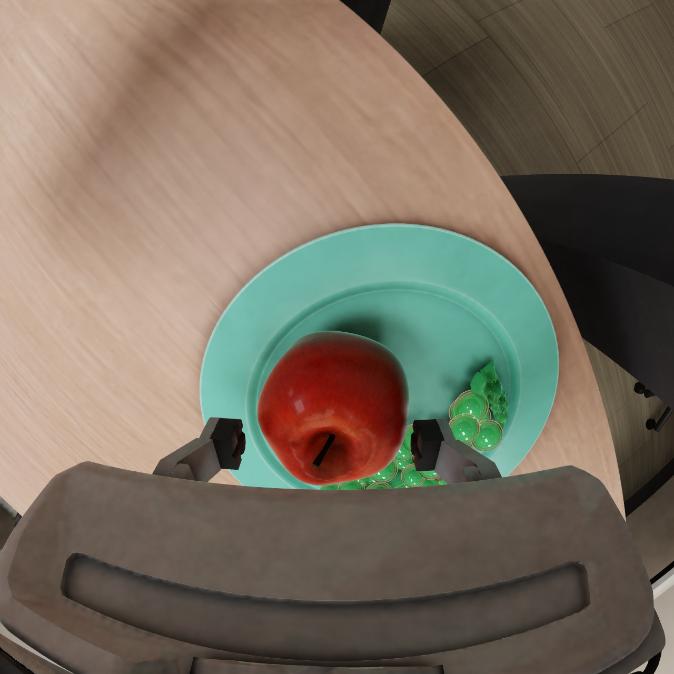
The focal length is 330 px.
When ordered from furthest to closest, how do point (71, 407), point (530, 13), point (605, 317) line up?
1. point (530, 13)
2. point (605, 317)
3. point (71, 407)

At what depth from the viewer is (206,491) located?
90mm

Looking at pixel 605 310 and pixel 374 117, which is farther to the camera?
pixel 605 310

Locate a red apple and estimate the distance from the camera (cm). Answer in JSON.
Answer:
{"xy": [305, 402], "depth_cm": 11.9}

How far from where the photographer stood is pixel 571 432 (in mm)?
232

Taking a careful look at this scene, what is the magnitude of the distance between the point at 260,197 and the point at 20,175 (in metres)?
0.193

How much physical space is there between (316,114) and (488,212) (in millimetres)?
107

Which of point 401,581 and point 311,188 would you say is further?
point 311,188

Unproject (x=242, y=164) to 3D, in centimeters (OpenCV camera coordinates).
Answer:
(-4.9, -9.0, 15.3)

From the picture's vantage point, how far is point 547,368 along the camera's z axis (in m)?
0.189

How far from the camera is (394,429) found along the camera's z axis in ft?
0.416

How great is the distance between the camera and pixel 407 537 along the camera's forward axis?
0.252 ft

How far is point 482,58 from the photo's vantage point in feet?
1.995

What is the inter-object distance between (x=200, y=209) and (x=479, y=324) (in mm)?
172

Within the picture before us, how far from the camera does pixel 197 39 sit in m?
0.120

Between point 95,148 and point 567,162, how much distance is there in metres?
1.074

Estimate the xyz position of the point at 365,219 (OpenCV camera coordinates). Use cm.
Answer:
(1.5, -6.2, 16.6)

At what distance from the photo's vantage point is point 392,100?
14.0 cm
